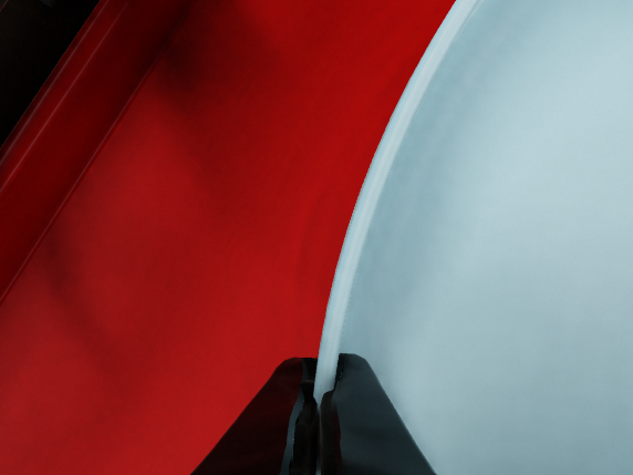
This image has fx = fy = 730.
The distance between the lens and pixel (577, 173) is 4 inches.
From the lens, pixel (365, 219) is about 3 inches away.
Relative to the camera, pixel (180, 318) sits at a depth of 7 inches.
The distance from the camera to pixel (8, 372) is 7 inches.
Of the two, pixel (410, 348) and pixel (303, 423), the one nearest the camera is pixel (303, 423).
The direct distance between pixel (303, 423) and pixel (180, 318) works out to 5 inches.
